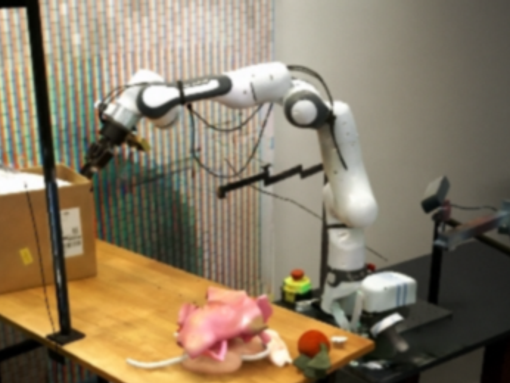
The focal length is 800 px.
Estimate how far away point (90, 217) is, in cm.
246.6
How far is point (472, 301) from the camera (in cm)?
260.5
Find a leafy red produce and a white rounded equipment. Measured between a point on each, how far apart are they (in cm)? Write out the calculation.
Leafy red produce: at (320, 361), depth ≈ 185.1 cm
White rounded equipment: at (397, 290), depth ≈ 217.5 cm
Difference in the image plane ≈ 31.0 cm
Depth difference = 217.5 - 185.1 = 32.4 cm
Straight-line distance = √(difference in the image plane² + depth difference²) = √(31.0² + 32.4²) = 44.8 cm
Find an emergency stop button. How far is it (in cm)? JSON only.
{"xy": [297, 282], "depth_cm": 258.3}
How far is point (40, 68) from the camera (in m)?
1.868
